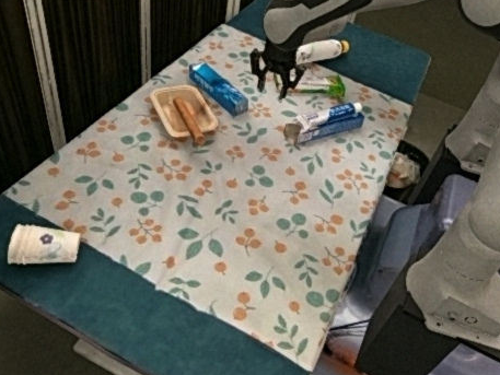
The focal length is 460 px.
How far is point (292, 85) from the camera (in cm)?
108.6
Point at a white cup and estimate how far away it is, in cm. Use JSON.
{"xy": [44, 248], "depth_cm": 81.5}
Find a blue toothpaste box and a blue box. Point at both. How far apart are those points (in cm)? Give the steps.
Blue toothpaste box: at (292, 130), depth ≈ 123.6 cm
Blue box: at (234, 108), depth ≈ 122.5 cm
Difference in the image plane ≈ 16.5 cm
Depth difference = 123.6 − 122.5 = 1.1 cm
Total distance = √(difference in the image plane² + depth difference²) = √(16.5² + 1.1²) = 16.5 cm
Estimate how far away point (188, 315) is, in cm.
83.0
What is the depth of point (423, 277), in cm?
91.0
